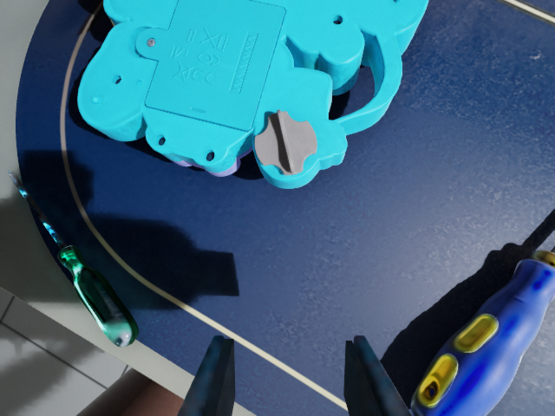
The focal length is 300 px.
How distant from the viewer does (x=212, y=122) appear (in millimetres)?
134

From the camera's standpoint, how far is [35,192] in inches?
7.33

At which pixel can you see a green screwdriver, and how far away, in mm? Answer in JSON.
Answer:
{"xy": [96, 284], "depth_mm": 167}

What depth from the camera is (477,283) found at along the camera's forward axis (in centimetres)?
16.4

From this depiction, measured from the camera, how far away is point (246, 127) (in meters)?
0.132

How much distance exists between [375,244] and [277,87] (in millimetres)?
98

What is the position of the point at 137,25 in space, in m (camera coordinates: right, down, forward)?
(-0.066, -0.086, 0.143)

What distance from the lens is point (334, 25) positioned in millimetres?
136

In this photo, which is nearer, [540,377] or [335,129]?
[335,129]

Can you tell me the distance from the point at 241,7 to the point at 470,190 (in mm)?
150

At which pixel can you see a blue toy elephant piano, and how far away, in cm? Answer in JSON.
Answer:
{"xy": [300, 98], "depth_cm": 13.3}

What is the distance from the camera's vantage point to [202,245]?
0.177 meters

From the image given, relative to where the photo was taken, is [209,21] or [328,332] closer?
[209,21]

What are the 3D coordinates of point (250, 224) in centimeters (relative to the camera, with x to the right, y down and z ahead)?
(-1.6, 0.9, 17.5)

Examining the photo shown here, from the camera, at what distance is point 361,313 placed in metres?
0.168

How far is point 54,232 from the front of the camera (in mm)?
178

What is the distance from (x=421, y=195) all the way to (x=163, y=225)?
5.85 inches

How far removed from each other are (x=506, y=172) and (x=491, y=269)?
0.054 metres
